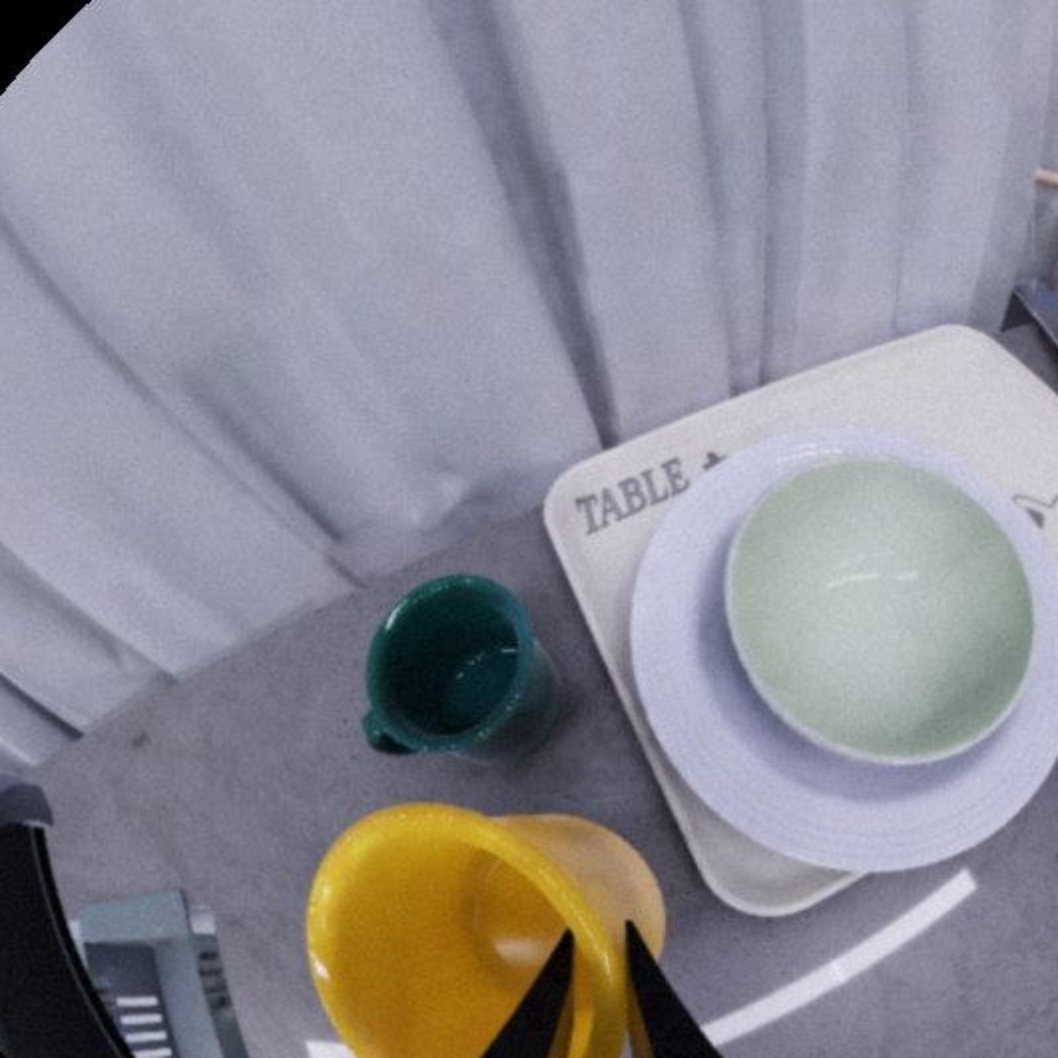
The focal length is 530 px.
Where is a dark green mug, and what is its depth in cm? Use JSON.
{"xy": [447, 684], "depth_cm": 27.3}
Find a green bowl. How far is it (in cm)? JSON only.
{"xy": [849, 566], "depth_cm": 24.8}
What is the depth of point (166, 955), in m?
0.286
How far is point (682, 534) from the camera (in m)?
0.255
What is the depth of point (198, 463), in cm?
23.2
